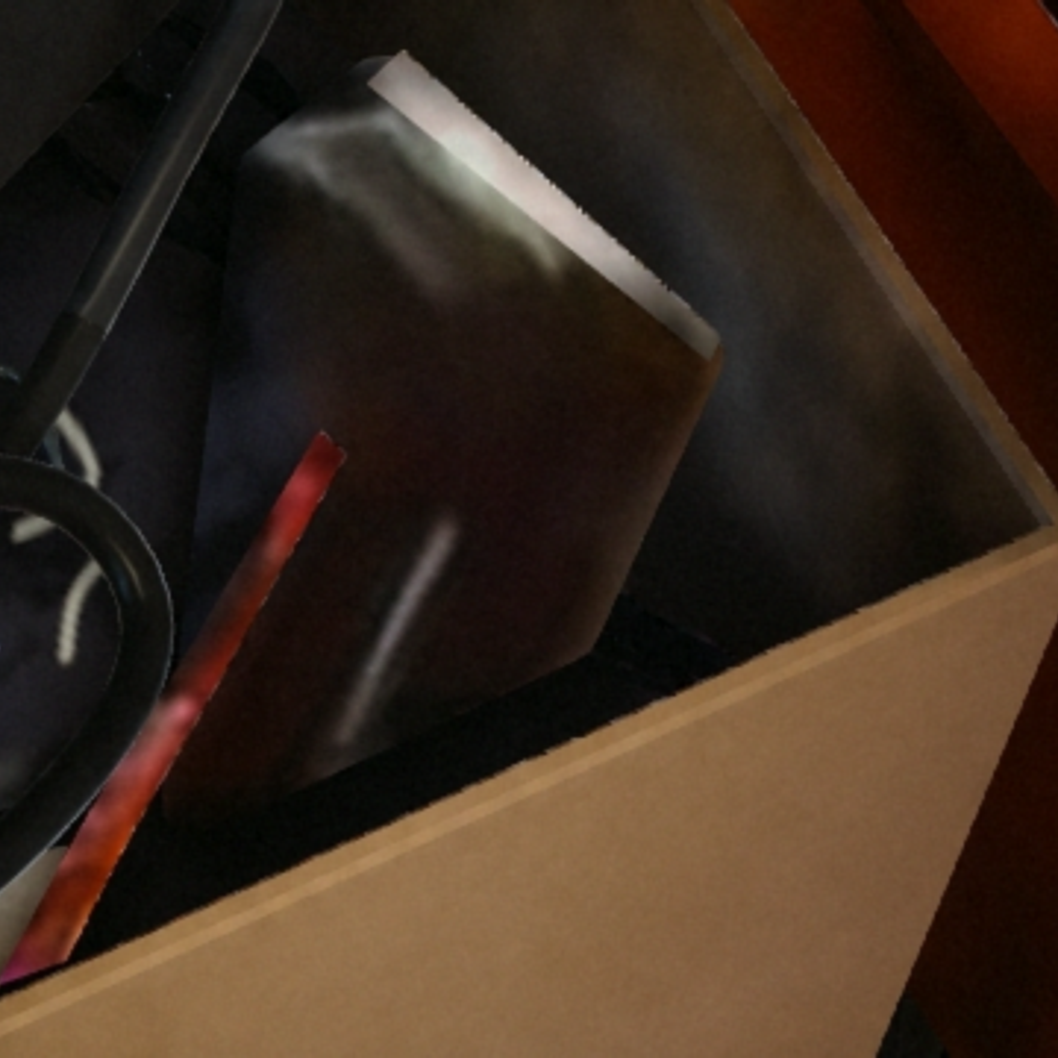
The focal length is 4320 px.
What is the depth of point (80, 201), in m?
0.456
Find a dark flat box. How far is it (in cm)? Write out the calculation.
Position in the image: (351, 445)
Edges: (197, 516), (599, 634)
Size in pixels = √((599 − 197)² + (634 − 516)²) = 419 px
Actual size ≈ 4.1 cm
Distance = focal length × actual size ÷ size in pixels = 4320 × 4.1 ÷ 419 = 42.3 cm
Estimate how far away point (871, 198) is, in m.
0.506
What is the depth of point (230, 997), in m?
0.404
